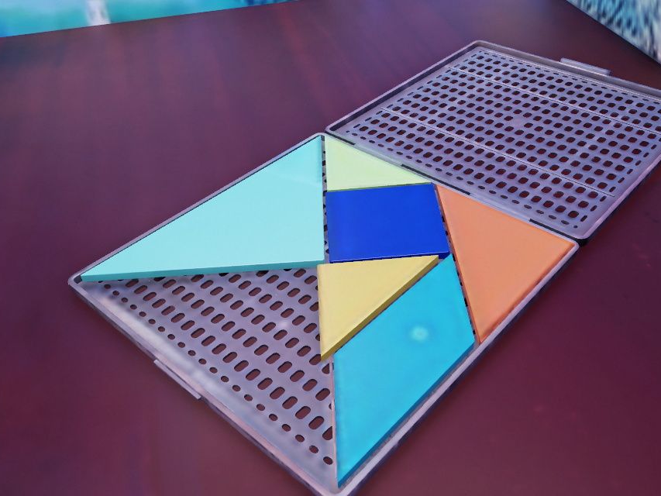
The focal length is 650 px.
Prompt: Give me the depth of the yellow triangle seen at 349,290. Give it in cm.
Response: About 24.8 cm.

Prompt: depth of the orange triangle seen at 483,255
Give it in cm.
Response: 25.8 cm from the camera.

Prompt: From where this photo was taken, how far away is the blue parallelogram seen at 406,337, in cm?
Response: 22.8 cm.

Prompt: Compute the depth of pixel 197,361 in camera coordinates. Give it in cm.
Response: About 23.1 cm from the camera.

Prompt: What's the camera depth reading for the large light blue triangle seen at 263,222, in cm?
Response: 28.3 cm.

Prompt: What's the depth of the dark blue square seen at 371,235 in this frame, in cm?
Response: The depth is 27.2 cm.

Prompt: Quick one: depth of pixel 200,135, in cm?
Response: About 35.5 cm from the camera.

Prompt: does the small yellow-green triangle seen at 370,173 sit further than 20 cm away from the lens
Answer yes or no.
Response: yes

